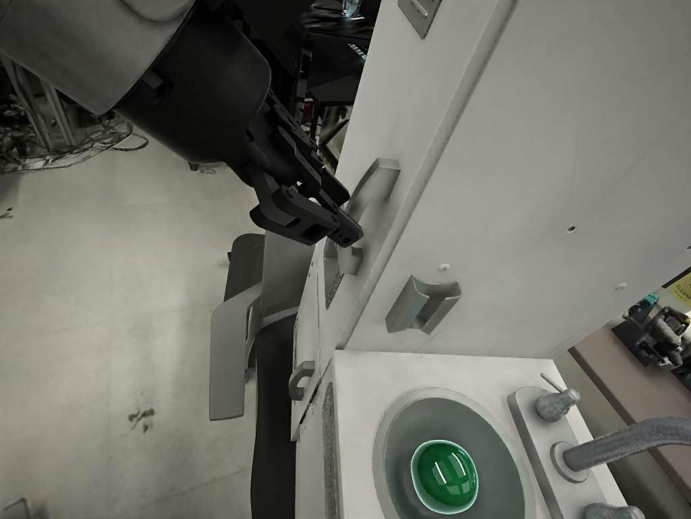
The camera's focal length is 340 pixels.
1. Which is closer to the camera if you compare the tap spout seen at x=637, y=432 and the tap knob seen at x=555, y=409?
The tap spout is the nearer one.
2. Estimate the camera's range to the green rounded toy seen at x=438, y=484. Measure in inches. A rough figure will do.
It's 13 inches away.
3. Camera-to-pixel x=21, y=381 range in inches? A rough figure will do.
Its depth is about 41 inches.
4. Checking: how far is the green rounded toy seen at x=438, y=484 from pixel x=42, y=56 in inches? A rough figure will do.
They're about 16 inches apart.
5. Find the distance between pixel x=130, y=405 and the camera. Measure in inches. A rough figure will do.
It's about 42 inches away.
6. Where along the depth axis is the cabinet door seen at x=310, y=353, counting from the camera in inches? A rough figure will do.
22 inches.
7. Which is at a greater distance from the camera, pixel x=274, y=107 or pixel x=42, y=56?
I think pixel x=274, y=107.
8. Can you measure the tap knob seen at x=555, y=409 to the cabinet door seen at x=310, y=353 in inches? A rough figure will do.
approx 13 inches
